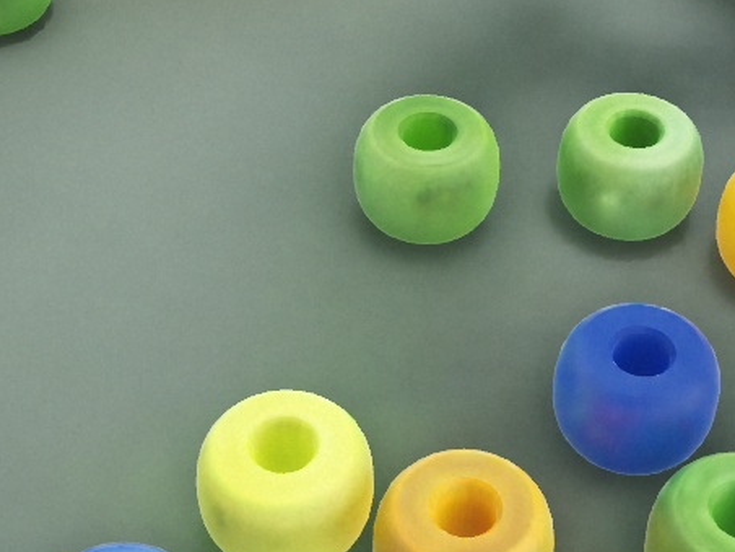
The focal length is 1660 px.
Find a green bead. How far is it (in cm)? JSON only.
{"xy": [621, 137], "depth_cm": 33.0}
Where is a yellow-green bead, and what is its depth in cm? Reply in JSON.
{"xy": [287, 513], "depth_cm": 25.6}
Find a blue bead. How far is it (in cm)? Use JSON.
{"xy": [608, 375], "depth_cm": 27.7}
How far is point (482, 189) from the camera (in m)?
0.317
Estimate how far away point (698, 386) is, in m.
0.277
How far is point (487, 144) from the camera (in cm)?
31.8
